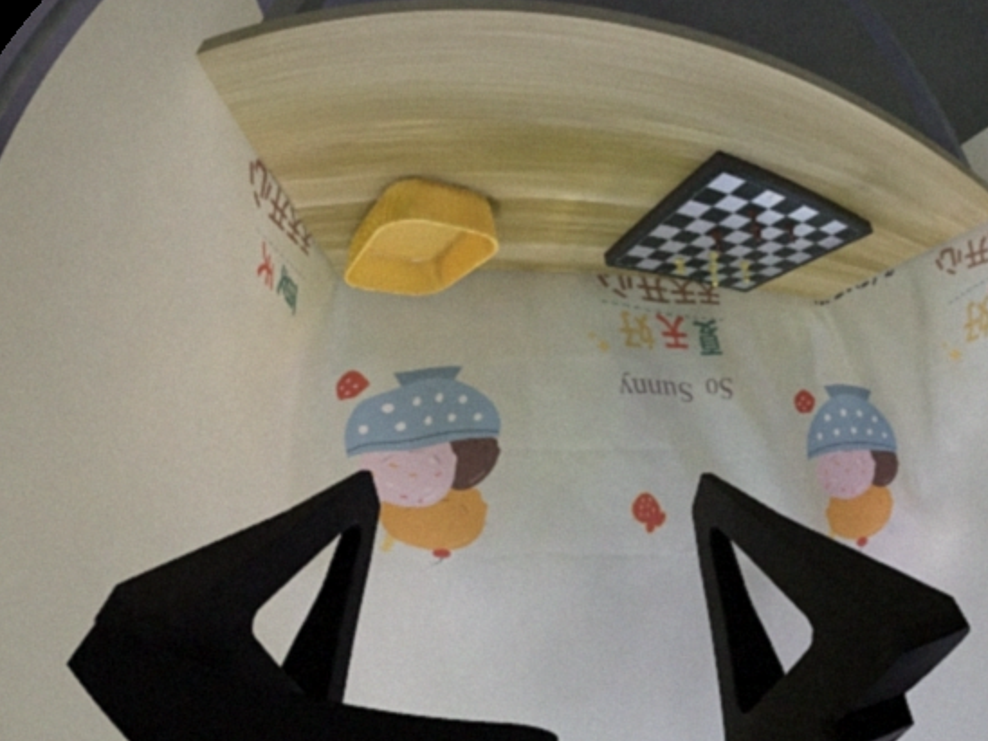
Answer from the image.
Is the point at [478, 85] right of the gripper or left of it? Left.
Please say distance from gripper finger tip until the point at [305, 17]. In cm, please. Approx. 41.7 centimeters.
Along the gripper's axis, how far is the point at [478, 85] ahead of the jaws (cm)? Approx. 35.8 centimeters.
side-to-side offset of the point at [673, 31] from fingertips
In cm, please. Right 11.3 centimeters.
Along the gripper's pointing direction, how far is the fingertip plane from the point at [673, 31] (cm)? Approx. 31.2 centimeters.
